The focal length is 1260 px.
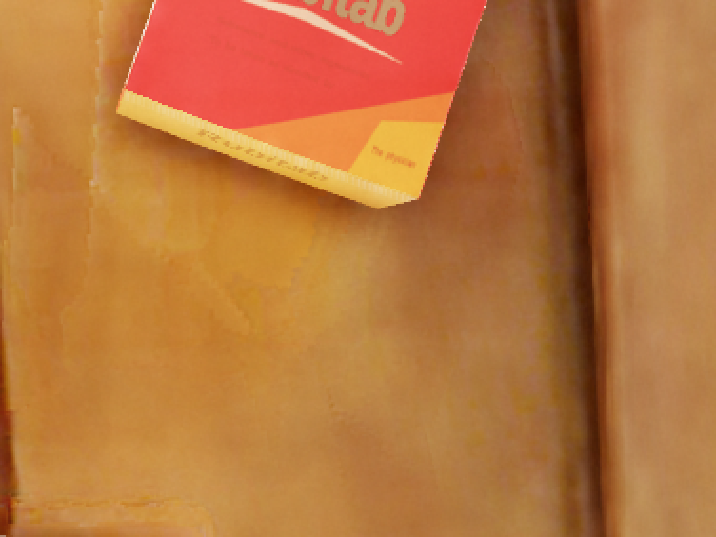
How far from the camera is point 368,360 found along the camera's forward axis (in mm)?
298

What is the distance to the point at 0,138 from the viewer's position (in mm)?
285

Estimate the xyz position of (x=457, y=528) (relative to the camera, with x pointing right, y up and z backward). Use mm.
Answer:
(24, -62, -300)

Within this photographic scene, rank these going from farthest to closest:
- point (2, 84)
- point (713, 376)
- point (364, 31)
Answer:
point (2, 84) → point (364, 31) → point (713, 376)

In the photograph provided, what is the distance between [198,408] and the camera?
29.2 centimetres

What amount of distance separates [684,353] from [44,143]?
0.148 meters

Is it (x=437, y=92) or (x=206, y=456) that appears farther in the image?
(x=206, y=456)

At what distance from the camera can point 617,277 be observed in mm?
288

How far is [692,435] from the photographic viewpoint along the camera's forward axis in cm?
25.1

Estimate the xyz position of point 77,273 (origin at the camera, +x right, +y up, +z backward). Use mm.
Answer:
(-65, -1, -288)

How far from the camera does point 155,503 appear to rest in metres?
0.290

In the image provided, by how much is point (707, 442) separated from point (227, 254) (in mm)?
115

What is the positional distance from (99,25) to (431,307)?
102 mm

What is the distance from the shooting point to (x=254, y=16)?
0.851 ft

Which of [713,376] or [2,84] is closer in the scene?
[713,376]

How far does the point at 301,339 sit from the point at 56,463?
0.208ft

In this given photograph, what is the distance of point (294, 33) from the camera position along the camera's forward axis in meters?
0.261

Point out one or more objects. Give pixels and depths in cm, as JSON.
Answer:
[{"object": "small red medicine box", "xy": [271, 54], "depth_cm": 26.0}]
